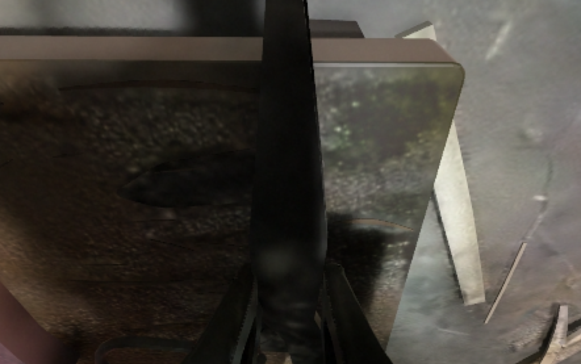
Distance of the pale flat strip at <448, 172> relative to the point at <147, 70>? 186 millimeters
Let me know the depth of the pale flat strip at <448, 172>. 208 millimeters
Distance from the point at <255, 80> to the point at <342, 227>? 58 millimeters
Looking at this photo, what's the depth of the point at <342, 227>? 114 millimeters
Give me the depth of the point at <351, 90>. 83 millimeters
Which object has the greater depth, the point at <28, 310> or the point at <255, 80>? the point at <28, 310>
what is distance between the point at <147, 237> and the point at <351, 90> 86 millimeters
